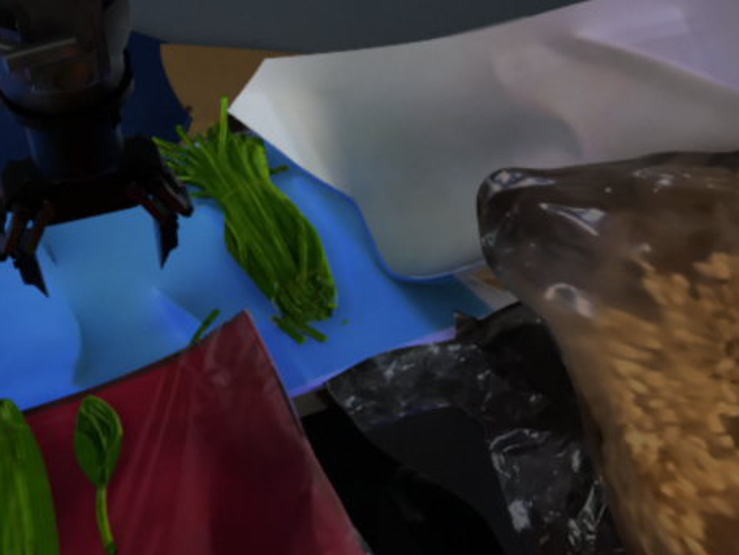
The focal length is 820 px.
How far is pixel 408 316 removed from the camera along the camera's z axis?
67.4 cm

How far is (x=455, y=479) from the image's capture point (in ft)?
1.786

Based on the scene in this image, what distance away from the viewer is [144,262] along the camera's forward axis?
721 mm

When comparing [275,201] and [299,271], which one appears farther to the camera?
[275,201]

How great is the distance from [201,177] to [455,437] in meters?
0.383

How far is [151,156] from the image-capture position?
1.533 feet

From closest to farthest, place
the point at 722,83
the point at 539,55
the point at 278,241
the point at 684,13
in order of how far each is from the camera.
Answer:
the point at 722,83
the point at 684,13
the point at 539,55
the point at 278,241

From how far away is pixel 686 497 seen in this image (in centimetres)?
37.9

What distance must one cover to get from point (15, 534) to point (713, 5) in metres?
0.523

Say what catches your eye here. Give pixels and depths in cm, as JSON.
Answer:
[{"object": "large white sheet", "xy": [570, 105], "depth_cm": 58.0}]

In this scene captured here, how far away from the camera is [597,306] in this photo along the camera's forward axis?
394 mm

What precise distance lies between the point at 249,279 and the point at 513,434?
0.279 meters

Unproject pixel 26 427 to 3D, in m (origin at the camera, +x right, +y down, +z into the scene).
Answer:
(-0.228, 0.100, 0.531)

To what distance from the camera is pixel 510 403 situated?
0.540m

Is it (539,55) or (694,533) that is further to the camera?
(539,55)

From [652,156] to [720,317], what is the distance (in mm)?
103

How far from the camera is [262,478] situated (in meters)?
0.470

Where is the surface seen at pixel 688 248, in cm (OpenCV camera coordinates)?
(15.3, -1.4, 41.3)
